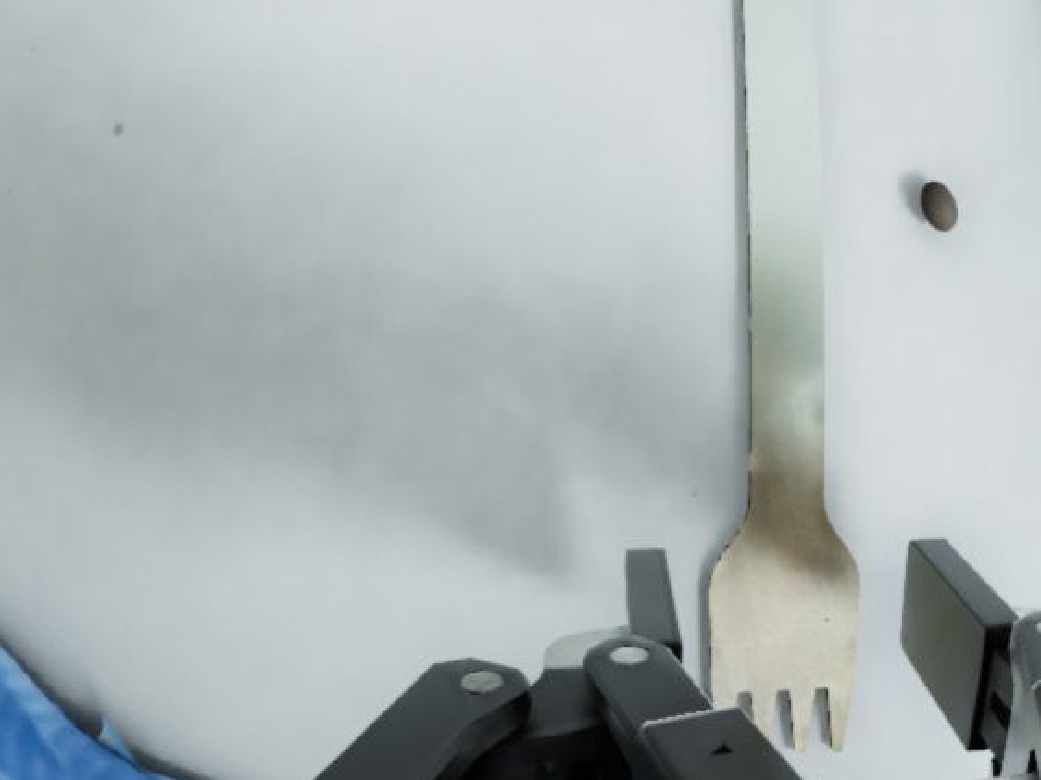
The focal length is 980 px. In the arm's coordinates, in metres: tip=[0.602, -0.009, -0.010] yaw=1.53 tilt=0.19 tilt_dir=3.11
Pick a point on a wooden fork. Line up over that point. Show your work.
Wooden fork: at (778, 556)
Where the gripper would land: (772, 578)
Gap right in the image ≈ 0.002 m
Gap up in the image ≈ 0.004 m
Image right, in the arm's axes = (cos(yaw), sin(yaw)) = (cos(1.53), sin(1.53)) = (0.041, 0.999)
Image up, in the arm's axes = (-sin(yaw), cos(yaw)) = (-0.999, 0.041)
Move = gap right · image right + gap up · image up = 0.002 · (0.041, 0.999) + 0.004 · (-0.999, 0.041) = (-0.004, 0.002) m
Goal = tip + move = (0.602, -0.009) + (-0.004, 0.002) = (0.598, -0.007) m
Length of the move = √((-0.004)² + 0.002²) = 0.004 m
Already lined up (within 0.02 m)? 0.004 < 0.02, so yes
